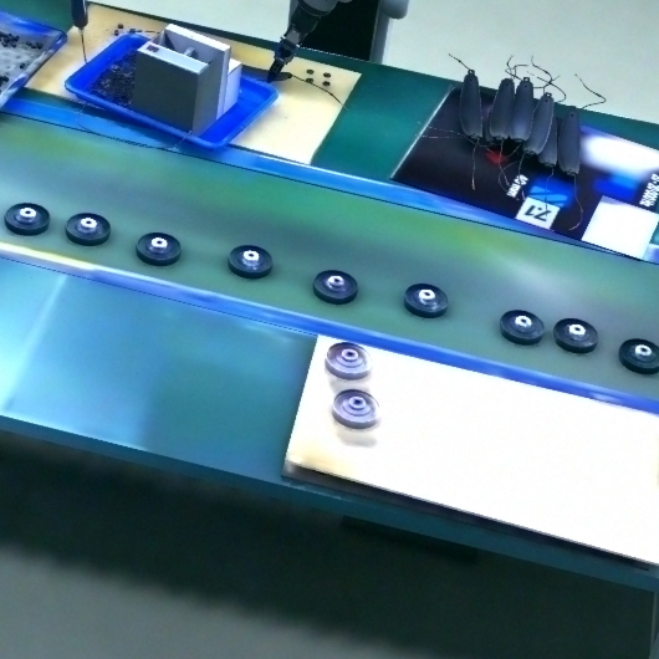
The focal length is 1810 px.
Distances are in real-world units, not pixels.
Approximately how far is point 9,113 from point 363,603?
1142mm

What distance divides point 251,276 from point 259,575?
0.78 metres

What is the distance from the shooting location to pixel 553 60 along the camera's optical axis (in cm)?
521.1

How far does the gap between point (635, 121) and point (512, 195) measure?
425 mm

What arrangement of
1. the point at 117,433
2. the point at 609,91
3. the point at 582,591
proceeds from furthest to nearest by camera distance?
1. the point at 609,91
2. the point at 582,591
3. the point at 117,433

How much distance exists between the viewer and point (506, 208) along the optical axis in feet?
10.57

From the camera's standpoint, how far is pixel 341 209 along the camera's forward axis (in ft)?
10.36

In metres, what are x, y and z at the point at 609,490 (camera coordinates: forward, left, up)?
(2.647, -0.410, -0.236)

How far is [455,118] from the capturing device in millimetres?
3431

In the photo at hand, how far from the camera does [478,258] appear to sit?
10.179ft

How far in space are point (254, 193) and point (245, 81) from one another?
0.32 metres

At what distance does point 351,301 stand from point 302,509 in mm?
813

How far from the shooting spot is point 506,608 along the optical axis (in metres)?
3.52

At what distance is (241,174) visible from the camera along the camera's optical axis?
319.7cm

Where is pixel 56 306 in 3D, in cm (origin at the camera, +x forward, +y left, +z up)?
(284.1, 43.0, 3.6)

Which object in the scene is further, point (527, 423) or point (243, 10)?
point (243, 10)

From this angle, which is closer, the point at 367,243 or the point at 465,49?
the point at 367,243

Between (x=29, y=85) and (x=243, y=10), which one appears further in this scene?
(x=243, y=10)

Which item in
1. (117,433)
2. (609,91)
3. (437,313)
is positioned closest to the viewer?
(117,433)

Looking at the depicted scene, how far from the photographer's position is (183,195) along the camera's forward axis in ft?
10.24

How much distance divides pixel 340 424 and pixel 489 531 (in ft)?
0.90

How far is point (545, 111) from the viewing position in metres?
3.43

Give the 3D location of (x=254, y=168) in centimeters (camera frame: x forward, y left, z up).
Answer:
(321.2, 13.4, 28.6)
